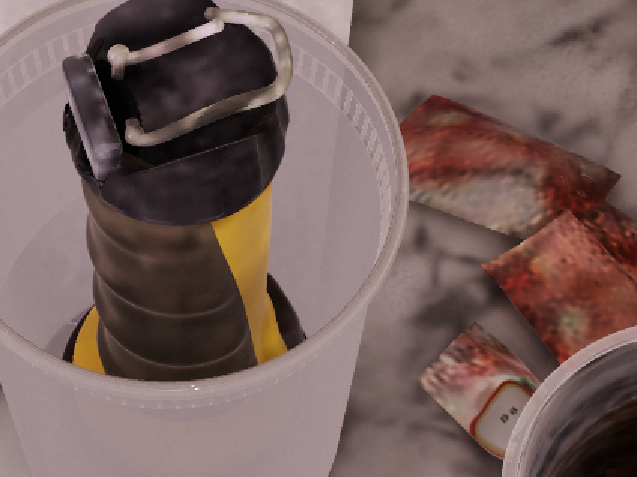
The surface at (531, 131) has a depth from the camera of 1.18 m.
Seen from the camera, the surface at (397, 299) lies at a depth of 1.15 m.
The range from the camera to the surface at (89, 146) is 0.94 m.
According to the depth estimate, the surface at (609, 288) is 1.14 m from the camera.
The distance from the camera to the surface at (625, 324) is 1.13 m.
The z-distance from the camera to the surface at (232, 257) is 0.98 m.
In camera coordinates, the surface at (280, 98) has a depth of 0.95 m.
